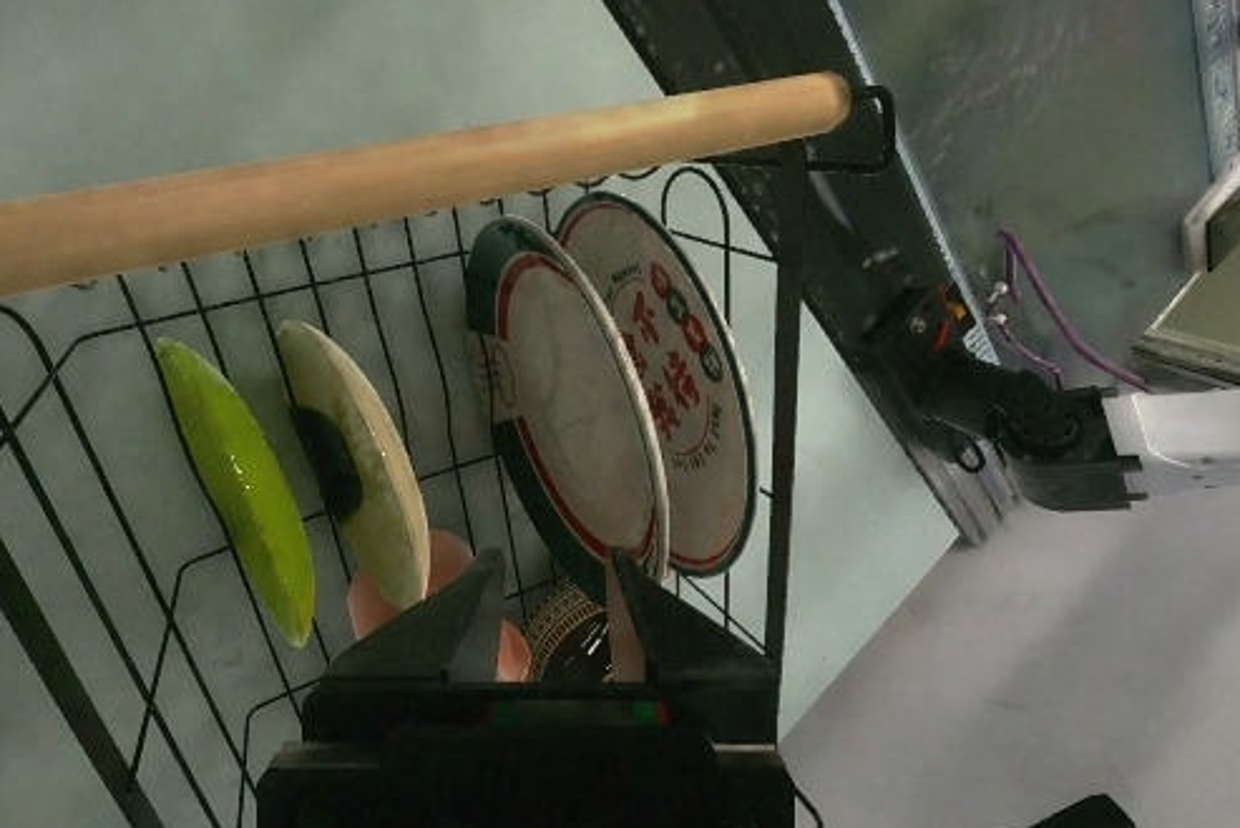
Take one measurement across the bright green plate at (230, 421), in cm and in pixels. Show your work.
True span ≈ 12.3 cm
Opposite edges: (179, 342), (311, 619)
Span in pixels = √((311 - 179)² + (619 - 342)²) = 307 px
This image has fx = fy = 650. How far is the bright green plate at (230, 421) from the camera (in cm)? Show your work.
Depth = focal length · true span / span in pixels = 650 · 12.3 / 307 = 26.0 cm
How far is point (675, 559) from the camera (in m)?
0.34
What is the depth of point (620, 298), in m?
0.36
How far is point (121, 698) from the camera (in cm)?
38.4
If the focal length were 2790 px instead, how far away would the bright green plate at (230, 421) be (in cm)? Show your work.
Depth = focal length · true span / span in pixels = 2790 · 12.3 / 307 = 111.8 cm
